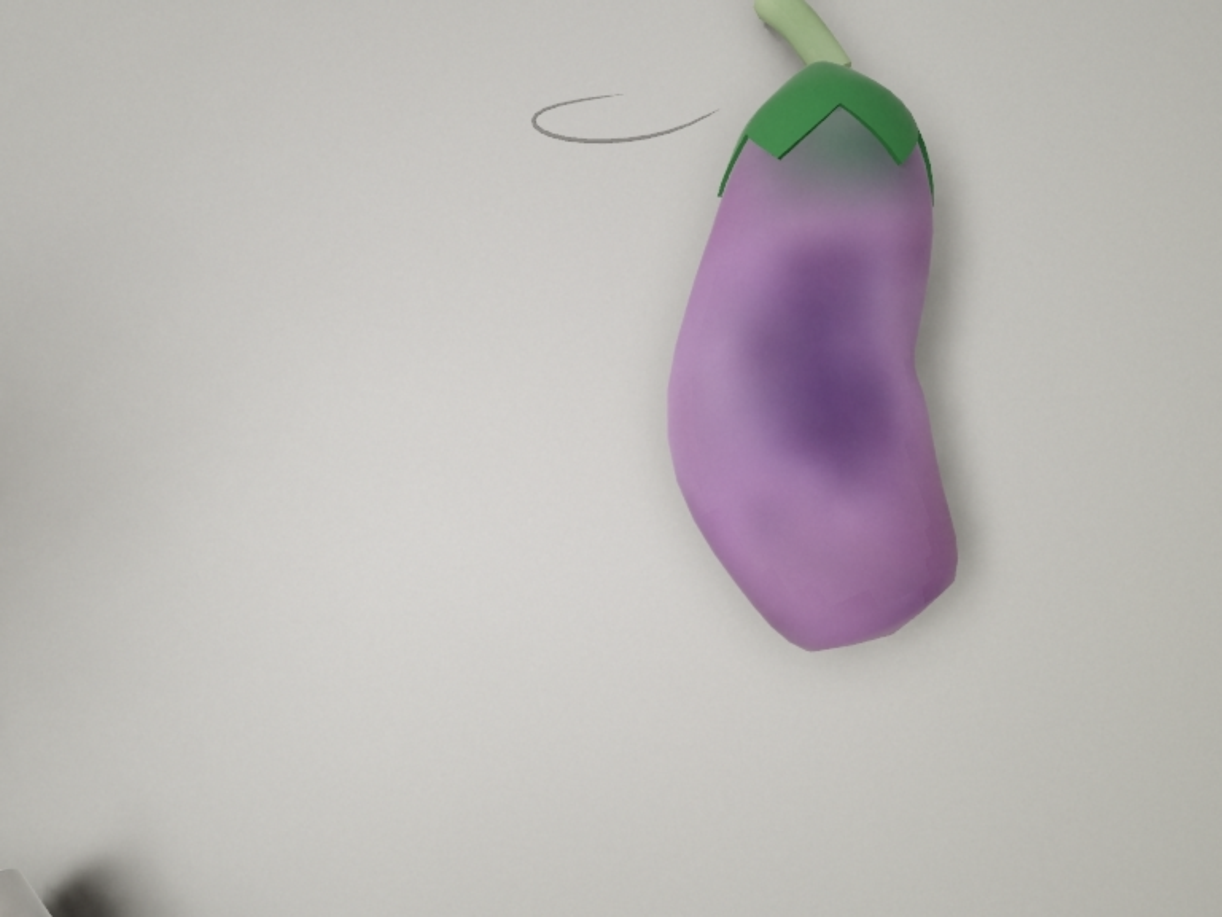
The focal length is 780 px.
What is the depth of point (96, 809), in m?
0.15
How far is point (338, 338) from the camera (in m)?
0.15
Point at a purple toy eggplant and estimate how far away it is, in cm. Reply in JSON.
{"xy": [829, 265], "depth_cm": 11.4}
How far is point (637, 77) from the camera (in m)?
0.15
